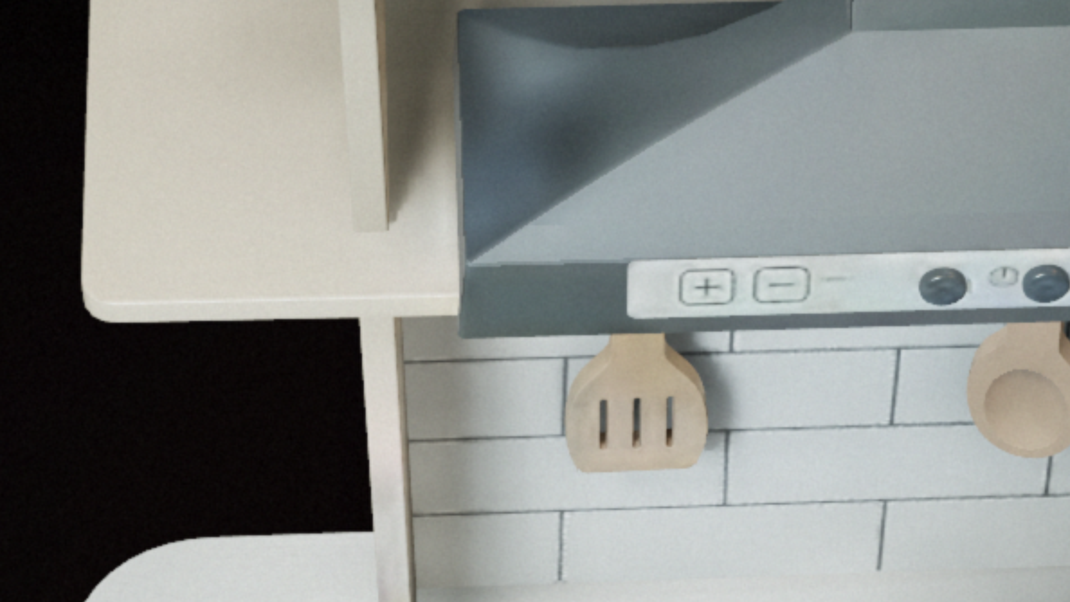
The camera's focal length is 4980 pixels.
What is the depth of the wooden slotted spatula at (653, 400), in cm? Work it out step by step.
Actual span ~ 4.1 cm
Endpoints: (565, 405), (706, 398)
Span in pixels = sqrt((706 - 565)**2 + (405 - 398)**2) = 141 px
Distance = focal length * actual span / span in pixels = 4980 * 4.1 / 141 = 144.8 cm
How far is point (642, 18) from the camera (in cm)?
131.4
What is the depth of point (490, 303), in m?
1.276
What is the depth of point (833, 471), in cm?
151.4
